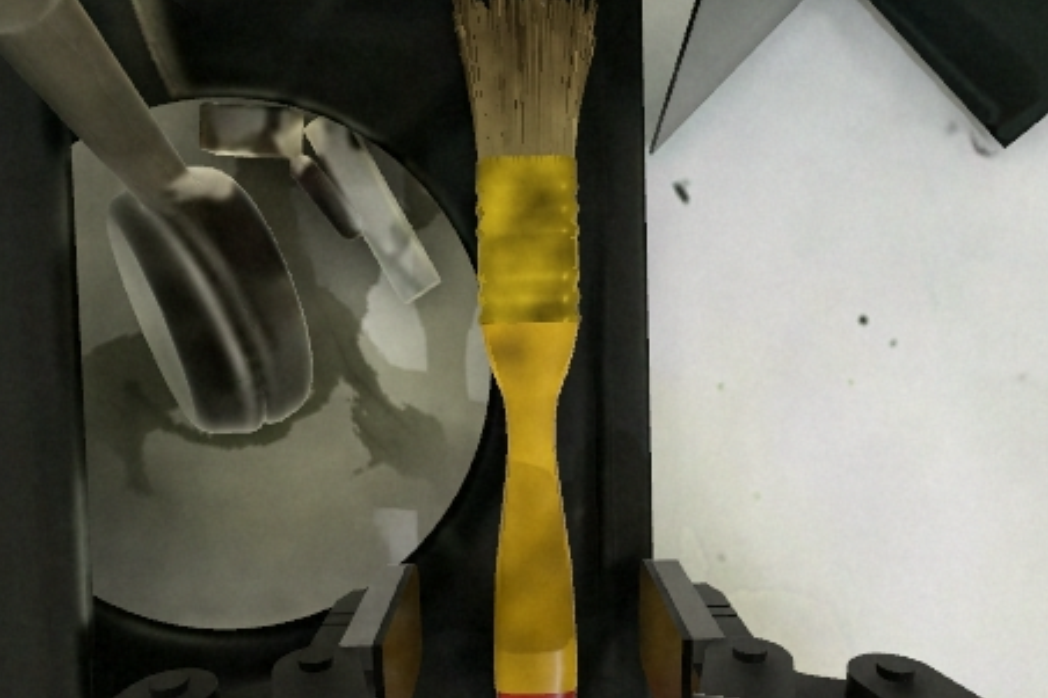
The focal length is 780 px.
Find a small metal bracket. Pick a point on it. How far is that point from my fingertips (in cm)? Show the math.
Where the fingertips would meet: at (530, 618), depth ~ 15.1 cm
Small metal bracket: at (395, 249), depth ~ 20.9 cm
Ahead = object depth - fingertip depth = 20.9 - 15.1 = 5.8 cm
Right of the fingertips ~ -3.6 cm
Down from the fingertips ~ -8.6 cm
Distance = sqrt(ahead**2 + right**2 + down**2) = sqrt(5.8**2 + (-3.6)**2 + (-8.6)**2) = 11.0 cm
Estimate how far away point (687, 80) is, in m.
0.178
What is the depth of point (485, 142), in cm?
15.5
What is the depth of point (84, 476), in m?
0.157
